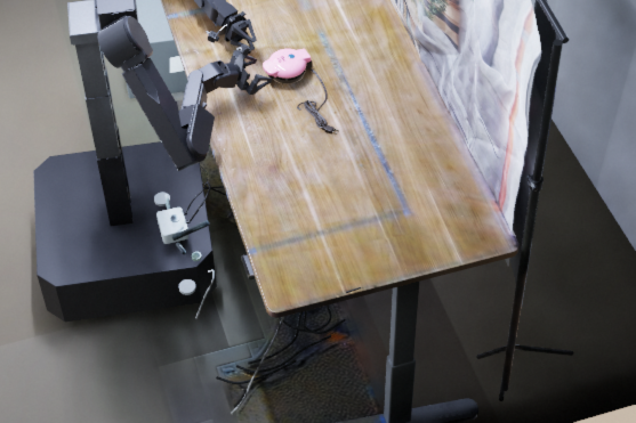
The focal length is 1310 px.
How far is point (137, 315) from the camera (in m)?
4.671
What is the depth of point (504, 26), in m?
3.429
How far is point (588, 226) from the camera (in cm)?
486.3
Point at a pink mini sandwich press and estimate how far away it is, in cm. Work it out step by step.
Location: (289, 66)
Edge pixels: (276, 51), (301, 79)
Size in pixels = √((301 − 276)² + (79 − 51)²) = 38 px
True size ≈ 12.1 cm
Distance = focal length × true size ÷ size in pixels = 1310 × 12.1 ÷ 38 = 417.1 cm
